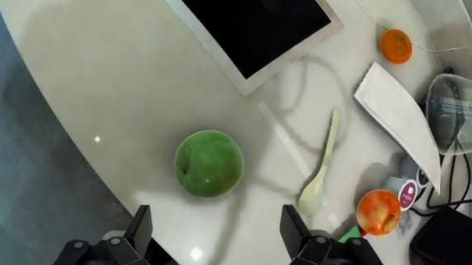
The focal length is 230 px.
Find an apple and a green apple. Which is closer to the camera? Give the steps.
Apple: at (379, 217), depth ≈ 24.6 cm
Green apple: at (203, 171), depth ≈ 21.2 cm
Comparison: 21.2 < 24.6
Closer to the camera: green apple
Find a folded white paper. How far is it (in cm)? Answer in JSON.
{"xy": [405, 125], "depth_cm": 25.5}
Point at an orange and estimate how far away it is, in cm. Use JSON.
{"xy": [399, 52], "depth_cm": 23.1}
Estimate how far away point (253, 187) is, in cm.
28.9
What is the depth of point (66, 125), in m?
0.263
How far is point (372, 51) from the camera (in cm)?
26.9
